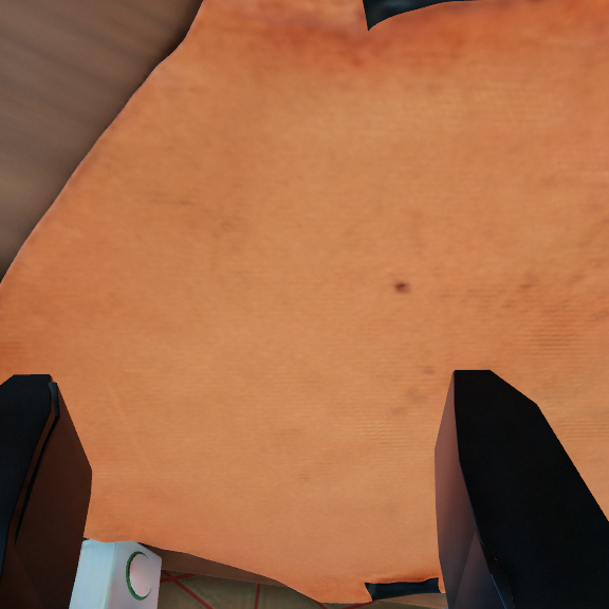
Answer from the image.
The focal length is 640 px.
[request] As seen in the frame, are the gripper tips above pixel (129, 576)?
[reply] Yes.
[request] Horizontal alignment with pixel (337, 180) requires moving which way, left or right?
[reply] From what I can see, right.
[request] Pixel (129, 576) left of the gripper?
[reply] yes
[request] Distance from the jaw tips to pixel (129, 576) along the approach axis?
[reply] 7.5 cm forward.
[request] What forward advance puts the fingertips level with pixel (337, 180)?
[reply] Roughly 7.0 cm ahead of the tips.
